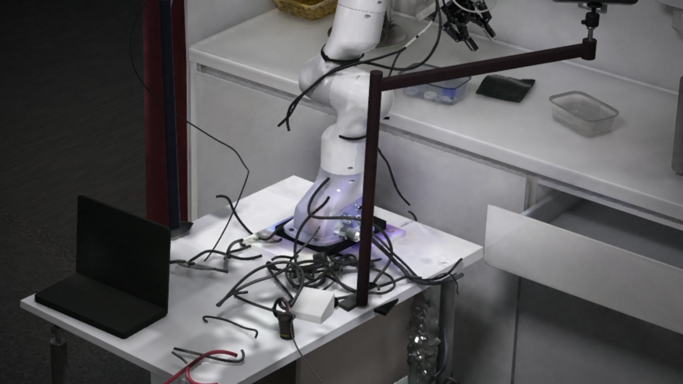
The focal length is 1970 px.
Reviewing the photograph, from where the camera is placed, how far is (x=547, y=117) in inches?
194.63

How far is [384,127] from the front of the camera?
5.009 metres

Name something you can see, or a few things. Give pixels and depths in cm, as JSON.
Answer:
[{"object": "clear plastic container", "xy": [574, 113], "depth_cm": 496.6}, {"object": "dark green cloth", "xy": [503, 91], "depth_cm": 505.5}, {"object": "laptop", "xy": [136, 249], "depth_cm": 428.0}]

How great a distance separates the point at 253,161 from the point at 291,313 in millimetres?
1078

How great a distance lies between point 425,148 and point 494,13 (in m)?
0.620

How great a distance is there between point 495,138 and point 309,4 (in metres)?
0.999

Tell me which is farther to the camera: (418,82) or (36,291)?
(36,291)

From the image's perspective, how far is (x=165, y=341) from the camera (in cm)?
418.5

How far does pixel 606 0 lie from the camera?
4049 mm

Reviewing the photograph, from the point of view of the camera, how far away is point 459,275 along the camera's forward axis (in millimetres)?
4505

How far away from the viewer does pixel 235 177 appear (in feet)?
17.600

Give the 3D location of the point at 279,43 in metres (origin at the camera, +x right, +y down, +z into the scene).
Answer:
(-0.169, -0.404, 5.350)

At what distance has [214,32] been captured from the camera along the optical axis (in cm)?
537.5

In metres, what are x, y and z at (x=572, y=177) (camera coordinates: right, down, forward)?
(0.548, -0.036, 4.675)

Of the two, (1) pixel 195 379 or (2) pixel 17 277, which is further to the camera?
(2) pixel 17 277

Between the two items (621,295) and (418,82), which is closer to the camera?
(418,82)

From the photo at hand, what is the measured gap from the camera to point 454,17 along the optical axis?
499.1 cm

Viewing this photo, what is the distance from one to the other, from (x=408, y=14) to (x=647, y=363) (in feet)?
4.399
